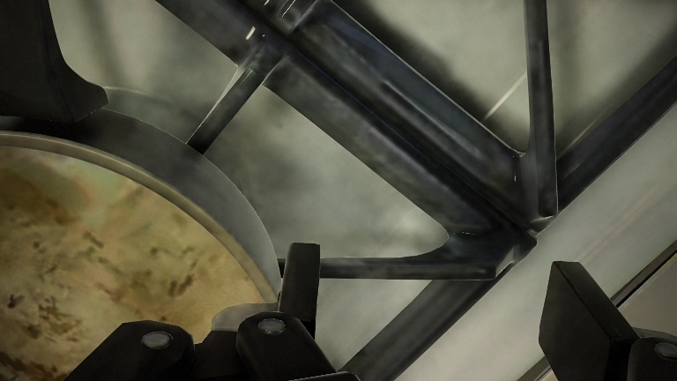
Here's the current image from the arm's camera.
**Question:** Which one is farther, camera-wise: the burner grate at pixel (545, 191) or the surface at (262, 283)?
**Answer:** the burner grate at pixel (545, 191)

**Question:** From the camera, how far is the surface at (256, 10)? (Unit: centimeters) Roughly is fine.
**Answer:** 25 cm

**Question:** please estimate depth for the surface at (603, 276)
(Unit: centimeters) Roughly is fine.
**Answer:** 30 cm

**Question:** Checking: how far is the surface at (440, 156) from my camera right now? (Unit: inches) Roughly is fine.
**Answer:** 11 in

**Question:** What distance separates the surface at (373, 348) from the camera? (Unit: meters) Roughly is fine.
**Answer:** 0.32 m

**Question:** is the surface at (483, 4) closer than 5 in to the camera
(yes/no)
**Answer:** no

